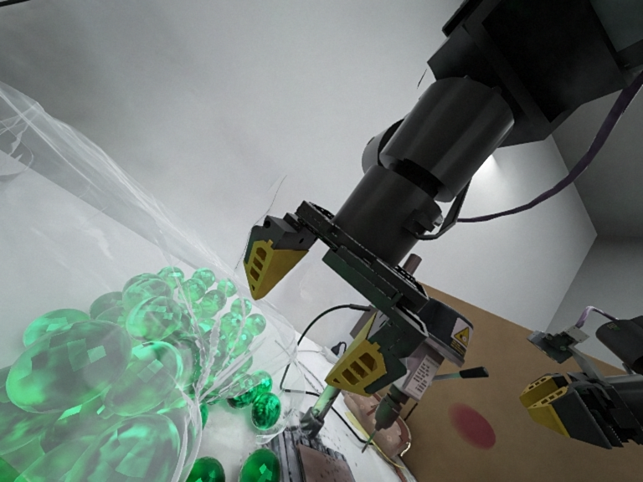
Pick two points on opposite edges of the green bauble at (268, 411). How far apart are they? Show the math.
True size: about 4.8 cm
Opposite edges: (251, 411), (280, 411)
Apparent size = 280 - 251 = 29 px
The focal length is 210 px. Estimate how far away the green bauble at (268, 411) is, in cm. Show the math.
Depth = focal length * true size / apparent size = 210 * 4.8 / 29 = 34.8 cm
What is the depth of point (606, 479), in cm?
38.0
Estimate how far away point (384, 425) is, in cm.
30.2
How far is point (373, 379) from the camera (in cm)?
12.3
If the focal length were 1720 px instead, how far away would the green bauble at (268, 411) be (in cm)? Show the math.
Depth = focal length * true size / apparent size = 1720 * 4.8 / 29 = 284.7 cm
